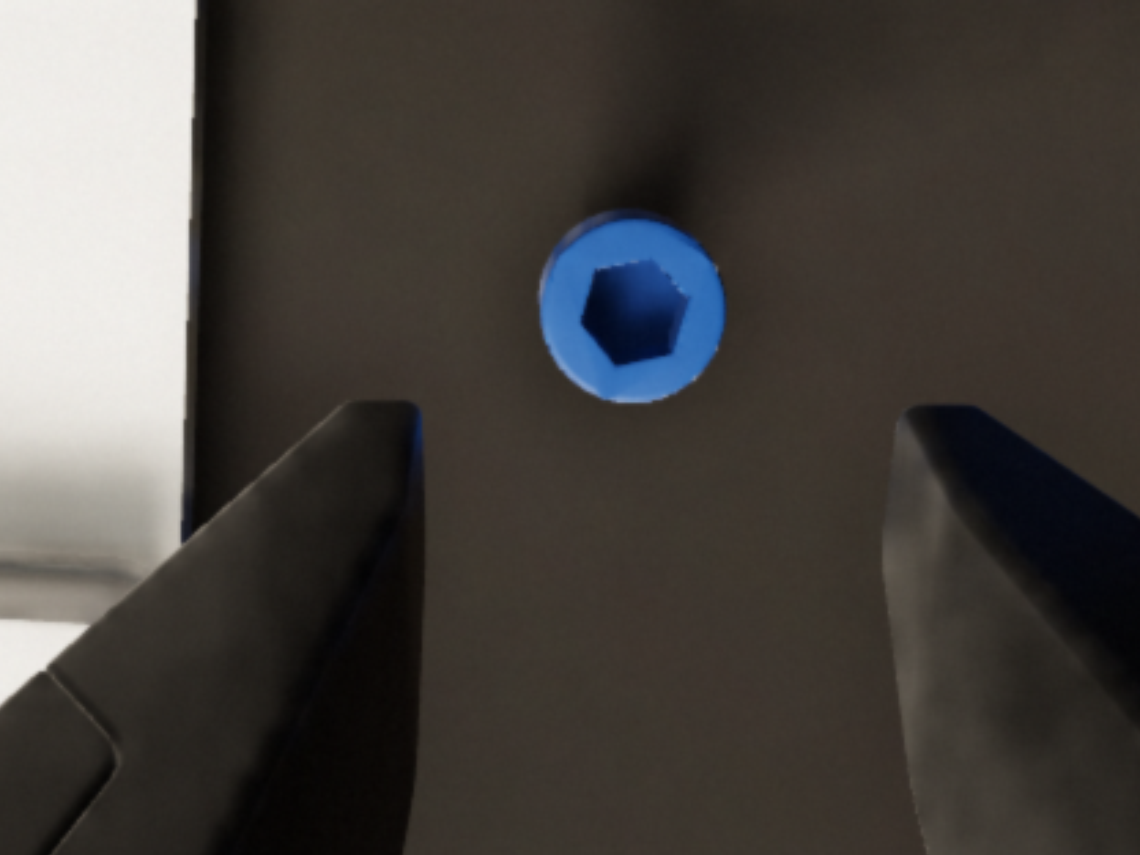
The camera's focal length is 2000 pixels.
### teleop here, will the small blue cylinder seen at column 634, row 321 fit between the pads at 2.6cm open?
Options: No | Yes
Yes

### Depth reading at the small blue cylinder seen at column 634, row 321?
Options: 14.1cm | 27.8cm
14.1cm

